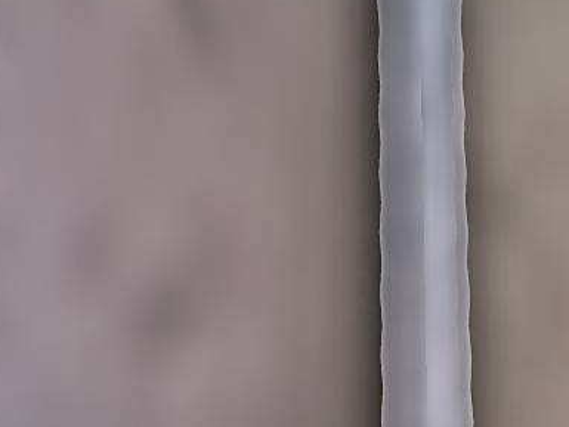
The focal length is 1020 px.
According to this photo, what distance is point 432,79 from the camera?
100 mm

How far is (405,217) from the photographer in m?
0.10

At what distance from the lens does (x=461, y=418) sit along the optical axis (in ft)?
0.31

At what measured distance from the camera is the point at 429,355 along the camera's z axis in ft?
0.31

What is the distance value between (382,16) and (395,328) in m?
0.03

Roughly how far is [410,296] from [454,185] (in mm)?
12

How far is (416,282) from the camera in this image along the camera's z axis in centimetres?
9.7

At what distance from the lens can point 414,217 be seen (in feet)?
0.32

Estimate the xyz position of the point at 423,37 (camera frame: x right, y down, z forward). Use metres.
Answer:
(0.014, -0.017, 0.100)

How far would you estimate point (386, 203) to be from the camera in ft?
0.33

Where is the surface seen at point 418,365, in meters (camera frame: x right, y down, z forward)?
(0.012, 0.014, 0.096)

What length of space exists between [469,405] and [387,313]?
1.1 centimetres

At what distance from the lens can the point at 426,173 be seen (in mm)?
98

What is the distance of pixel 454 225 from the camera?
9.8 cm

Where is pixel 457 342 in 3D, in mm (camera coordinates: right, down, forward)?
(16, 12, 96)
